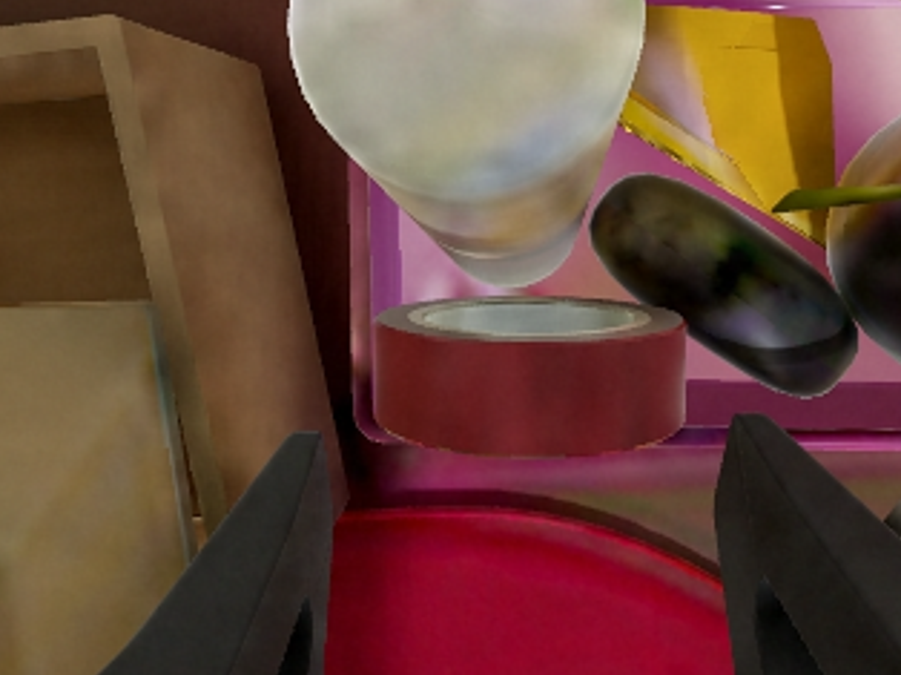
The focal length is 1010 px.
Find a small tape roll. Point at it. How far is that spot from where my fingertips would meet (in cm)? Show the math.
Where the fingertips would meet: pixel (523, 467), depth ≈ 10.0 cm
Small tape roll: pixel (440, 380), depth ≈ 10.8 cm
Ahead = object depth − fingertip depth = 10.8 − 10.0 = 0.8 cm
Right of the fingertips ≈ -0.8 cm
Down from the fingertips ≈ -0.8 cm
Straight-line distance = √(ahead² + right² + down²) = √(0.8² + (-0.8)² + (-0.8)²) = 1.4 cm
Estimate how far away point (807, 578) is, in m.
0.07
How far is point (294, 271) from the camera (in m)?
0.14
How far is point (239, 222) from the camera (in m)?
0.12
